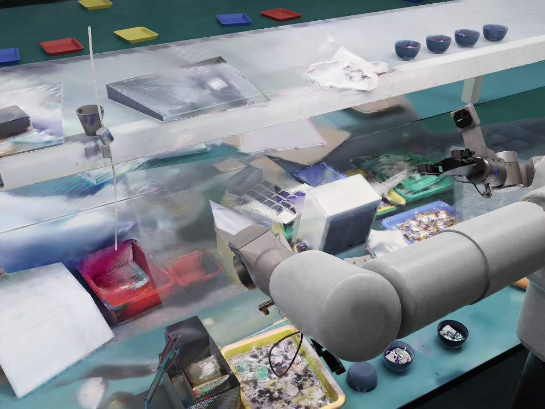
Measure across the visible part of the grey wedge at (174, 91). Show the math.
True span: about 25.9 cm
Opposite edges: (119, 102), (245, 78)
Apparent span = sqrt((245 - 119)^2 + (102 - 78)^2) = 128 px
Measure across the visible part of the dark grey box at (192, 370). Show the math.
True span: about 14.3 cm
Opposite edges: (170, 325), (205, 397)
Apparent span = sqrt((205 - 170)^2 + (397 - 325)^2) = 80 px
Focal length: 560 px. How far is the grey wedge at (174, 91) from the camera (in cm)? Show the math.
Depth = focal length * true span / apparent span = 560 * 25.9 / 128 = 113.3 cm
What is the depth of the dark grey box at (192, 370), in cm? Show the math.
Depth = focal length * true span / apparent span = 560 * 14.3 / 80 = 100.1 cm
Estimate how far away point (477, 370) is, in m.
1.138
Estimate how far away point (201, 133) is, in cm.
108.3
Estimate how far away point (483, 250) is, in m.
0.608
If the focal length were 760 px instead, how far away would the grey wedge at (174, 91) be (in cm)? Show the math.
Depth = focal length * true span / apparent span = 760 * 25.9 / 128 = 153.8 cm
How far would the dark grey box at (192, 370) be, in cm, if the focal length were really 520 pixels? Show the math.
Depth = focal length * true span / apparent span = 520 * 14.3 / 80 = 93.0 cm
